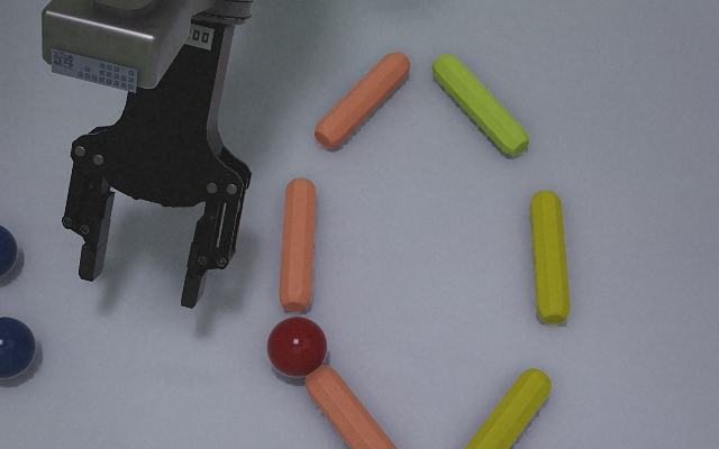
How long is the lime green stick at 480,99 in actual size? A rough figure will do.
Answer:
8 centimeters.
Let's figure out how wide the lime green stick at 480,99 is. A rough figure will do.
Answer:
2 centimeters.
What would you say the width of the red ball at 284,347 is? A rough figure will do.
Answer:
3 centimeters.
